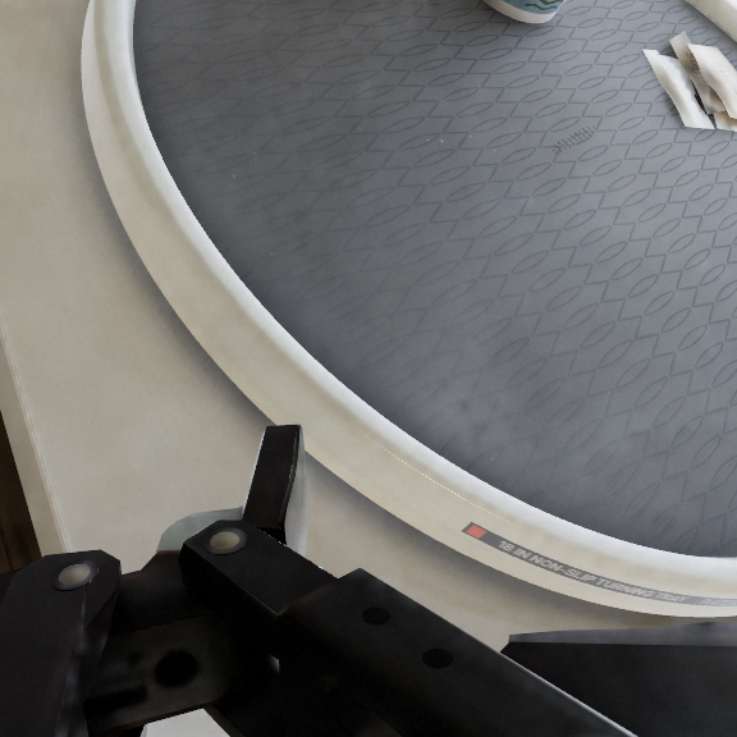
Q: The sachet @ (685, 92): lateral and vertical shift needed to align the TCP (inches)?
A: right 6.1; up 2.2
Q: The point at (630, 587): lateral and vertical shift needed to align the TCP (inches)?
A: right 2.3; down 3.6
Q: Could you estimate how far the sachet @ (685, 92) is from the camera (inches)? Number only.
A: 18.4
